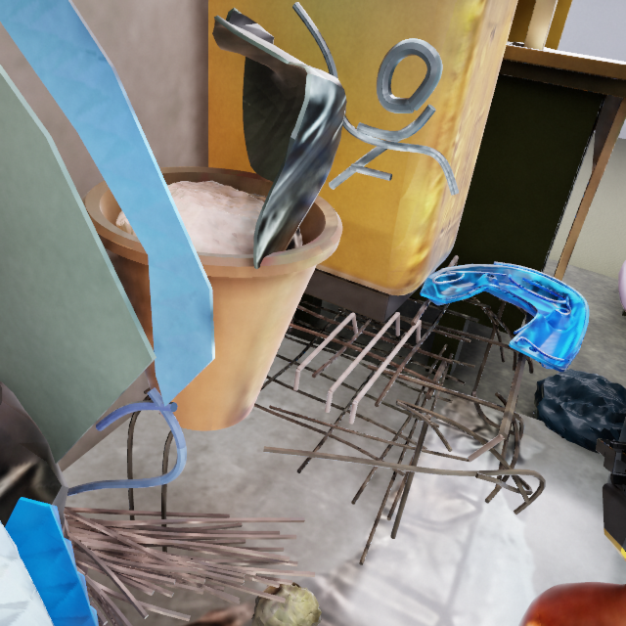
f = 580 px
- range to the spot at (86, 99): 10.6 inches.
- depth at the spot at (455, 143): 21.8 inches.
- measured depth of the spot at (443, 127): 20.8 inches.
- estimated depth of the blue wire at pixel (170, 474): 14.2 inches.
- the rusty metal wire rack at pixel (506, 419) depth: 19.3 inches.
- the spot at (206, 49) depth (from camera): 25.3 inches.
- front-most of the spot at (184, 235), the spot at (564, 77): The spot at (184, 235).
